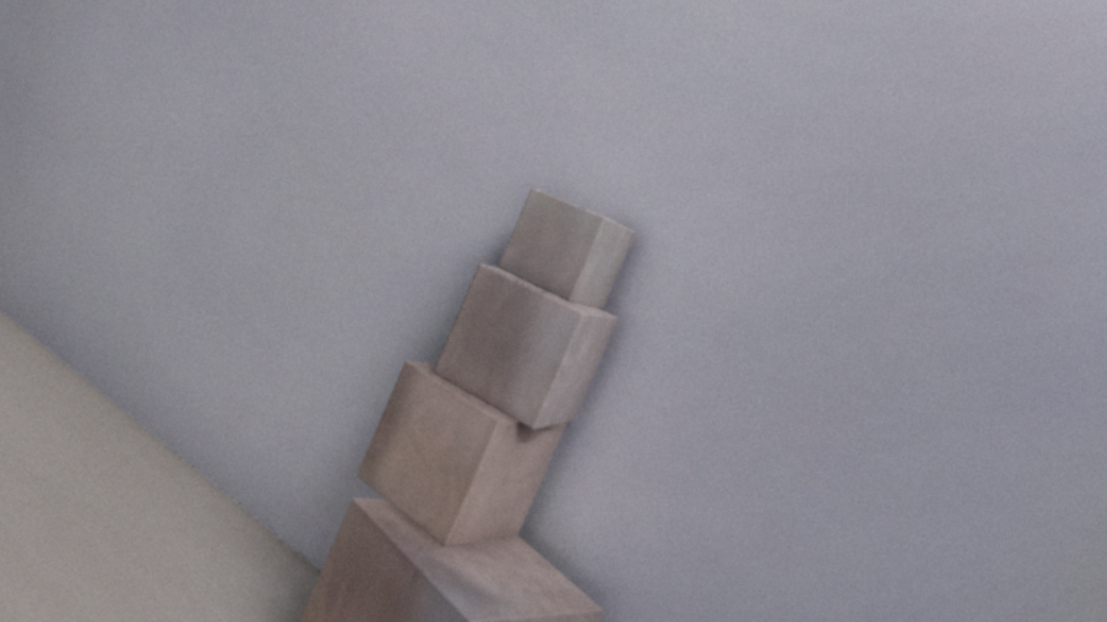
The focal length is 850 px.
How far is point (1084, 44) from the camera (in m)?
0.317
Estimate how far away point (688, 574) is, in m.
0.354
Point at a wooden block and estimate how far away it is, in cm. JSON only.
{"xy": [556, 358], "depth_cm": 34.0}
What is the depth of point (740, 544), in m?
0.346
